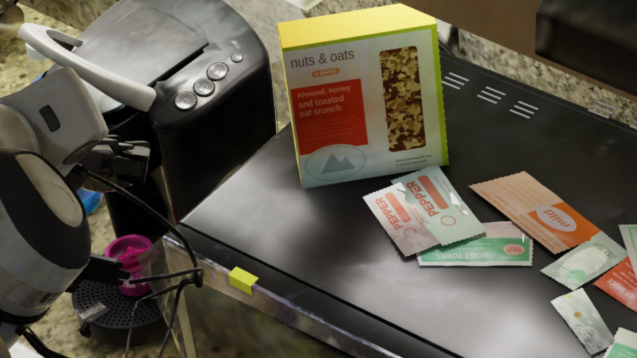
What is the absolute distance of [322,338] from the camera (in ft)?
6.108

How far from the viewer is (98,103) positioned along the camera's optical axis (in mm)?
2069

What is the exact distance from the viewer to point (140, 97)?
205.6 cm

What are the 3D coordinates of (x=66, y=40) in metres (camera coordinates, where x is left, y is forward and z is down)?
(0.244, 2.126, -0.134)

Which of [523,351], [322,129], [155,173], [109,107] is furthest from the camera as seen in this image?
[155,173]

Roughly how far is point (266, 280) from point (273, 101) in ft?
0.994

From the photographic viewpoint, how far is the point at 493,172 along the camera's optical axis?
1.967 meters

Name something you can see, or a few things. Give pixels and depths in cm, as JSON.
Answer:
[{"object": "packet", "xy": [410, 233], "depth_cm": 191.0}]

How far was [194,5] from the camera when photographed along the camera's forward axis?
216.2cm

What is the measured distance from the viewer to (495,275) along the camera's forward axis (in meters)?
1.869

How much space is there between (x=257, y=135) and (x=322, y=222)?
0.239m

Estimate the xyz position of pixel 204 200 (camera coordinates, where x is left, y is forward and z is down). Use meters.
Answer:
(0.103, 1.977, 0.020)

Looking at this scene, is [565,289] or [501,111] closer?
[565,289]

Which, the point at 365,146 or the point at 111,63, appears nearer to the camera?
the point at 365,146

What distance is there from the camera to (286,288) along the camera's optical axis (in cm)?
188.2

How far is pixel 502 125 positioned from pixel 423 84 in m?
0.130

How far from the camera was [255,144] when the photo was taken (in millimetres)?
2161

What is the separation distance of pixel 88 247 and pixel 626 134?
579 millimetres
